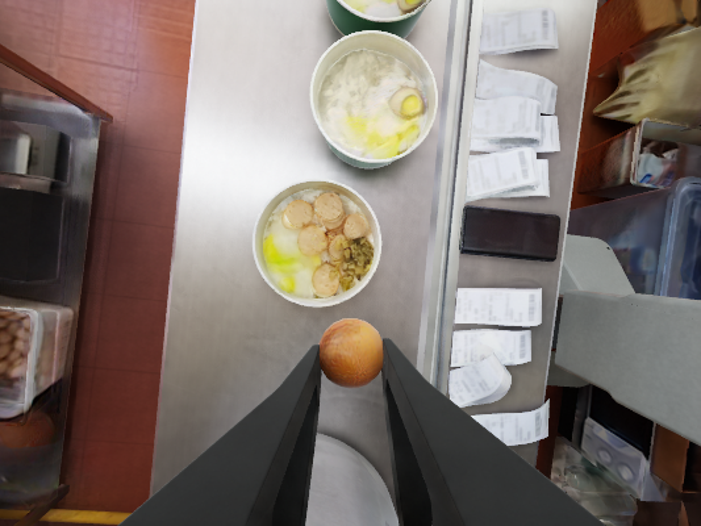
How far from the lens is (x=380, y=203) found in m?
0.424

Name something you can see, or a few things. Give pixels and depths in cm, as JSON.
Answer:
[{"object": "black phone", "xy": [525, 238], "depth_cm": 43.7}, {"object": "fish ball", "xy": [355, 351], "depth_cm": 9.9}, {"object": "metal rail", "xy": [454, 109], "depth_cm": 40.9}, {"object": "curled ticket", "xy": [479, 349], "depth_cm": 44.4}, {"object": "white order ticket", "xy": [530, 28], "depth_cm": 42.1}]

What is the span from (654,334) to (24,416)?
64.54 inches

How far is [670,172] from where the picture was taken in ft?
3.387

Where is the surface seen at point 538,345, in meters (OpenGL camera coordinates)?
(0.305, -0.134, -0.453)

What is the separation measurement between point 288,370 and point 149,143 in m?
1.161

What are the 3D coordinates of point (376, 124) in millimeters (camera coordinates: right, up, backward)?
(34, 184, -370)

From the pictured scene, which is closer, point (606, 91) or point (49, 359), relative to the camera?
point (49, 359)

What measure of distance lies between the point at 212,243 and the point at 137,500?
1419mm

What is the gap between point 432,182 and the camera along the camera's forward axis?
1.408 ft

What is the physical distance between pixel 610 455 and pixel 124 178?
2106mm

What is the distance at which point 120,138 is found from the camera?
109.2cm

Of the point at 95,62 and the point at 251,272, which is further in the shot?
the point at 95,62

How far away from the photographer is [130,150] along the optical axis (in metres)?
1.096

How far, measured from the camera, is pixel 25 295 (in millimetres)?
1007

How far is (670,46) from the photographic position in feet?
3.215

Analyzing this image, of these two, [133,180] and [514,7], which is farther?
[133,180]

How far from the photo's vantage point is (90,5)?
1.066 m
